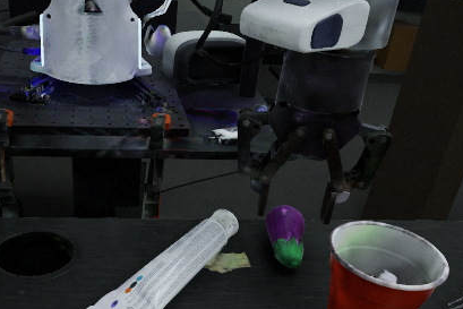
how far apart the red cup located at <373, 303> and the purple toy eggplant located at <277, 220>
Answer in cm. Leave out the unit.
18.1
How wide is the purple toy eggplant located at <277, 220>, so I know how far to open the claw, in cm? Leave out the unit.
3.3
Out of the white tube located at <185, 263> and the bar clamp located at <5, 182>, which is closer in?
white tube
